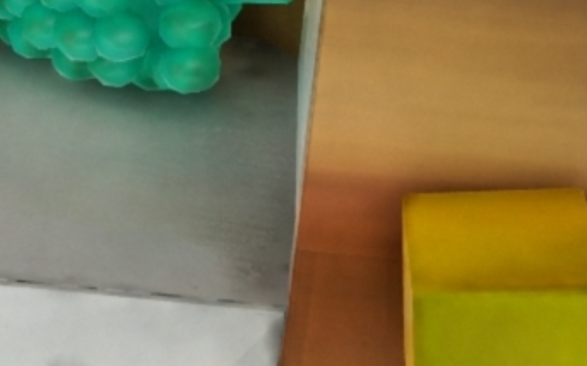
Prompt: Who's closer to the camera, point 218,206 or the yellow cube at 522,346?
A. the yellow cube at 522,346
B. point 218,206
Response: A

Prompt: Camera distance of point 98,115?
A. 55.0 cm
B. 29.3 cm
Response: B

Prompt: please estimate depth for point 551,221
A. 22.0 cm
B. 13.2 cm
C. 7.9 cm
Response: A

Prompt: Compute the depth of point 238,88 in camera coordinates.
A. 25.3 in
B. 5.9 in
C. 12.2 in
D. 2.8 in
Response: C

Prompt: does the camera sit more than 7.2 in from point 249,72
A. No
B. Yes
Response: B

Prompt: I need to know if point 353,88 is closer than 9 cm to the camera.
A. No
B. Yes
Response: A

